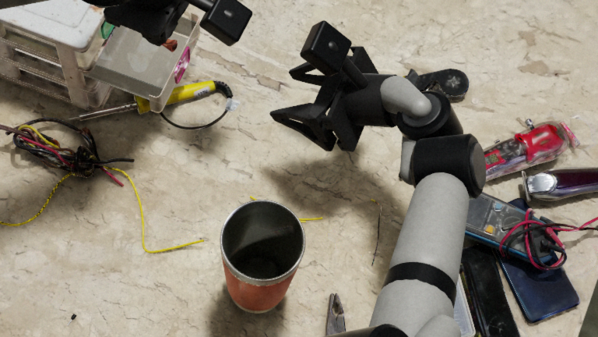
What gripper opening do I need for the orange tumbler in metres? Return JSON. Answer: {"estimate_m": 0.085}
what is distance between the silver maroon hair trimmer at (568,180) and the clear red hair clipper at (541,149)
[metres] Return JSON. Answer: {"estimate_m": 0.050}
